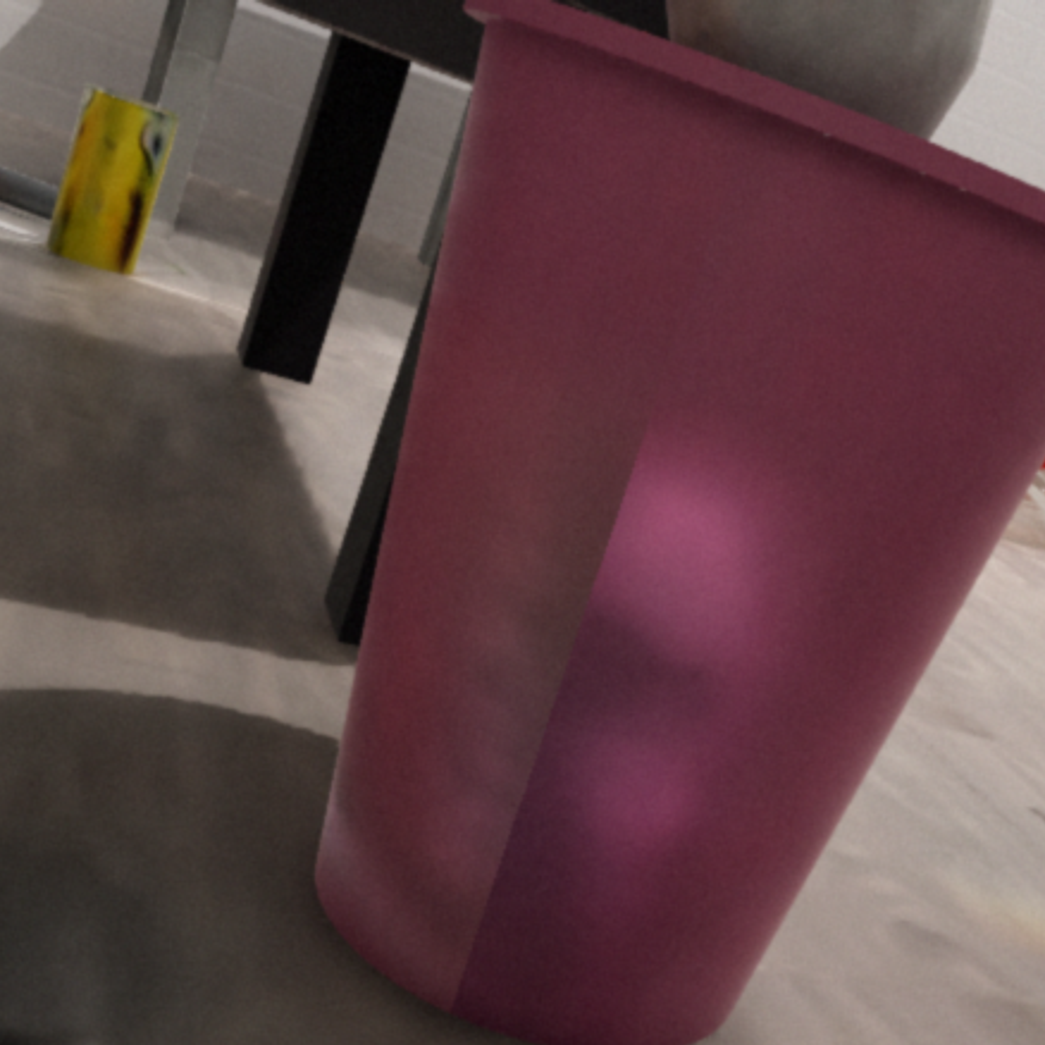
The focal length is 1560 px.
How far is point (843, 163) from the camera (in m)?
0.317
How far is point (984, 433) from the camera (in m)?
0.356
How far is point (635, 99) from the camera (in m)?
0.325
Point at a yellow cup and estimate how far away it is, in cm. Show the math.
Position in the image: (103, 130)
Edge pixels: (84, 264), (134, 97)
Size in pixels = √((134 - 84)² + (264 - 97)²) = 174 px
Real size ≈ 12.4 cm
Distance = focal length · real size / size in pixels = 1560 · 12.4 / 174 = 111.2 cm
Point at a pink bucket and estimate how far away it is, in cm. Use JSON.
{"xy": [845, 385], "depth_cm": 33.5}
